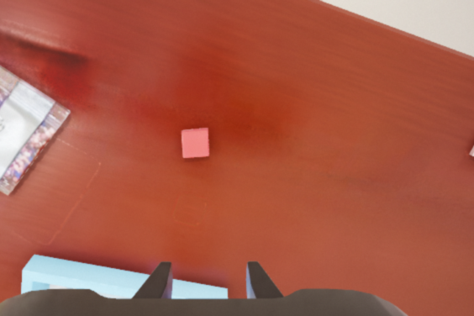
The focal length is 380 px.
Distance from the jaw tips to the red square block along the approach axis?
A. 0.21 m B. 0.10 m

B.

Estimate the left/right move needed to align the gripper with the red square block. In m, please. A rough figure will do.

left by 0.01 m

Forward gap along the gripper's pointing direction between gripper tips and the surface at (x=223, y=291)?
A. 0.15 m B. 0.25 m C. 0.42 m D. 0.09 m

D.

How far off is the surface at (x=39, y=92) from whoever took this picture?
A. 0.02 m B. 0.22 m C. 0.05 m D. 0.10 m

B.

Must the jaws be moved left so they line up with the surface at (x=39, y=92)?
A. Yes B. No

A.

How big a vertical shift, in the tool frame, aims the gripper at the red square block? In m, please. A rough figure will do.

up by 0.01 m

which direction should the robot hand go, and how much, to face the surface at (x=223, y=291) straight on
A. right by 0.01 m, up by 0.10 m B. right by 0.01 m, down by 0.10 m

B.

